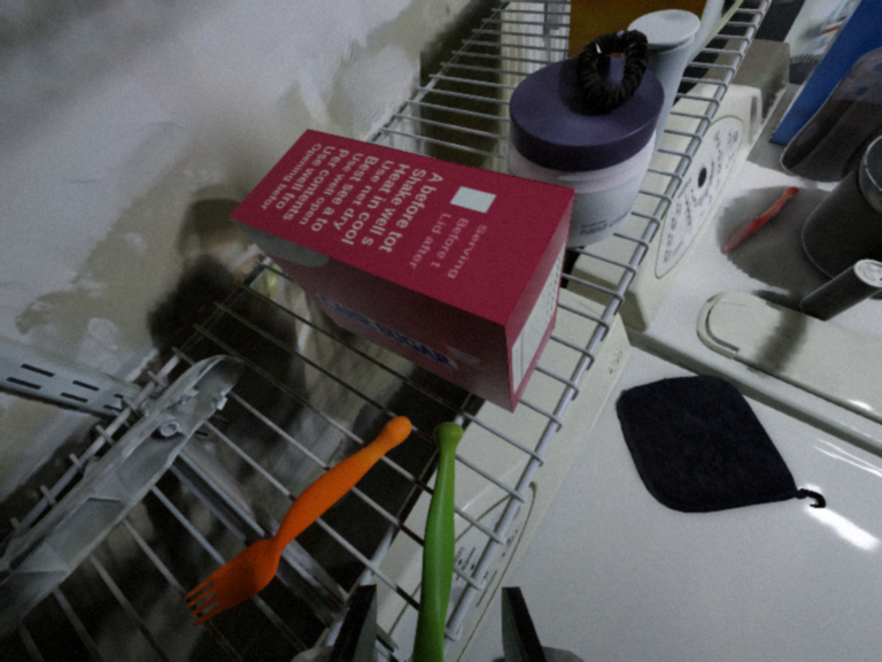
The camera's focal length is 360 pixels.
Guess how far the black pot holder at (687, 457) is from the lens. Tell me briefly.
Close to 45.3 centimetres.

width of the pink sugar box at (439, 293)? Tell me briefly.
It measures about 16.1 centimetres.

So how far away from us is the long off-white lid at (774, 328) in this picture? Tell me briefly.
51.2 centimetres.

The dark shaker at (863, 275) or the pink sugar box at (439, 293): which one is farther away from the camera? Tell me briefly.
That's the dark shaker.

